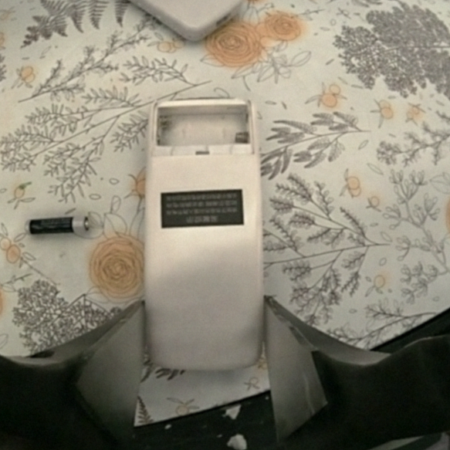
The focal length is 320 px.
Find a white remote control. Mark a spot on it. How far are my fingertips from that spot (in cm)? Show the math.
Where the fingertips would meet: pixel (204, 293), depth: about 14.4 cm
White remote control: pixel (183, 213), depth: about 14.2 cm
Ahead = object depth - fingertip depth = 14.2 - 14.4 = -0.2 cm
Right of the fingertips: about -0.9 cm
Down from the fingertips: about -3.6 cm
Straight-line distance = sqrt(ahead^2 + right^2 + down^2) = sqrt((-0.2)^2 + (-0.9)^2 + (-3.6)^2) = 3.7 cm
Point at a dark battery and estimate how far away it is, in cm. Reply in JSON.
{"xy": [69, 224], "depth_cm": 18.0}
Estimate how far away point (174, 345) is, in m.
0.139
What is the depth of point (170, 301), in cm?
14.1
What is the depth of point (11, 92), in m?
0.186
